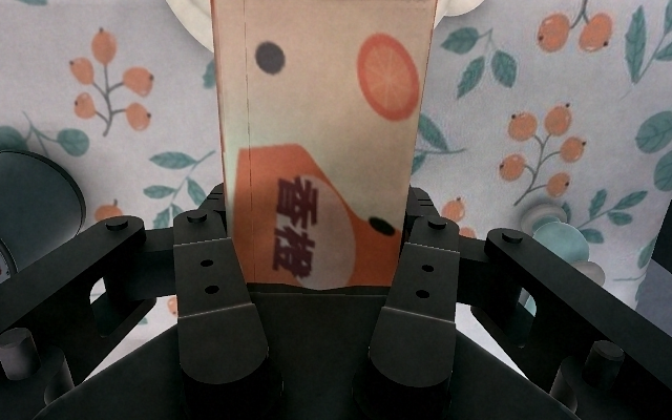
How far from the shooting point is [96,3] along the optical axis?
0.264 m

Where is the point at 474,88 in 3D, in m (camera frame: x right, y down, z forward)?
(0.097, -0.086, 0.296)

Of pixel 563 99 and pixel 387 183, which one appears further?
pixel 563 99

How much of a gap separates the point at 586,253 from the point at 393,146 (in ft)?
0.825

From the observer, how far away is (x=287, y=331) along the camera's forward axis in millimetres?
75

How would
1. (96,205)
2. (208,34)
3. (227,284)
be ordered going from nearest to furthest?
(227,284)
(208,34)
(96,205)

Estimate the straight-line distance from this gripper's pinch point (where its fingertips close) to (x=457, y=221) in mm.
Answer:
215

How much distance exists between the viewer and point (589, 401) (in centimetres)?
7.2

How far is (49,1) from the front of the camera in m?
0.263

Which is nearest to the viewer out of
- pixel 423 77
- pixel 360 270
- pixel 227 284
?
pixel 227 284

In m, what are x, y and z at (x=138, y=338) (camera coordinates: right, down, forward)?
(-0.179, 0.116, 0.379)

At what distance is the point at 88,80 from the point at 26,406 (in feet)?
0.900

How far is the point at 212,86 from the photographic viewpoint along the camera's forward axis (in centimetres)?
28.8

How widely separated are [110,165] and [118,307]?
0.238 m

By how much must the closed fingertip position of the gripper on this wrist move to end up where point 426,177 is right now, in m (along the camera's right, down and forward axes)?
(0.075, -0.021, 0.172)

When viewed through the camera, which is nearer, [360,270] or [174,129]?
[360,270]

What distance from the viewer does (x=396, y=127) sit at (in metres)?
0.102

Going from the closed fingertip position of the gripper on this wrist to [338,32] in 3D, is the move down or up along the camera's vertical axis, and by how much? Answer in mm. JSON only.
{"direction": "up", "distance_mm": 36}

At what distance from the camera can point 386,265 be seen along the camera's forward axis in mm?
119

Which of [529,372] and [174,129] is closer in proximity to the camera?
[529,372]

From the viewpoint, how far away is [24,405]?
6.7 cm

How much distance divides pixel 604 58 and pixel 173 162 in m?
0.313

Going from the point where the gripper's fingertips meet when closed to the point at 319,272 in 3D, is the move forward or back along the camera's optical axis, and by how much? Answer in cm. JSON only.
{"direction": "back", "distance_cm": 3.2}

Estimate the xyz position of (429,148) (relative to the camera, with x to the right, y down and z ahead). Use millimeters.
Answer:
(70, -46, 314)

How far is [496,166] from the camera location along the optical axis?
0.321 m

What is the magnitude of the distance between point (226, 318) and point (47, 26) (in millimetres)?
296

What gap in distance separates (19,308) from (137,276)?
3.1cm
